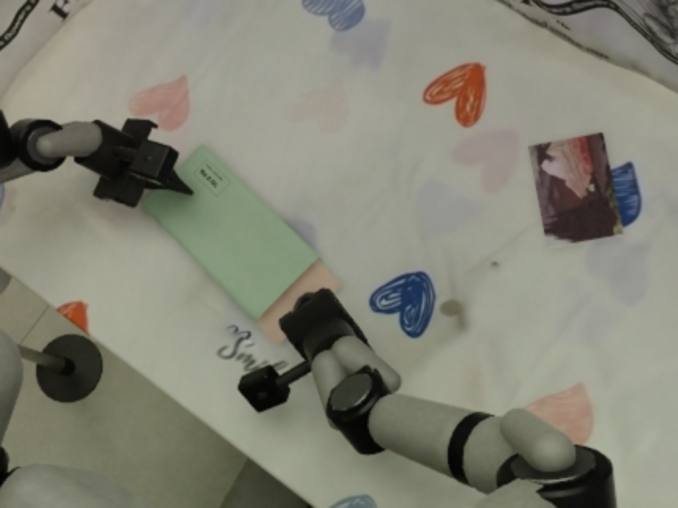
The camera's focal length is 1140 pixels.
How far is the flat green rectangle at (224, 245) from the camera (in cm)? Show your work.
Actual span ≈ 10.6 cm
Opposite edges: (202, 268), (265, 205)
Span in pixels = √((265 - 202)² + (268 - 205)²) = 89 px
Depth = focal length · actual span / span in pixels = 1140 · 10.6 / 89 = 135.8 cm
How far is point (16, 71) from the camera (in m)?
1.48
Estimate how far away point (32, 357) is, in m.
1.99
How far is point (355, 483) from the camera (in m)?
1.29
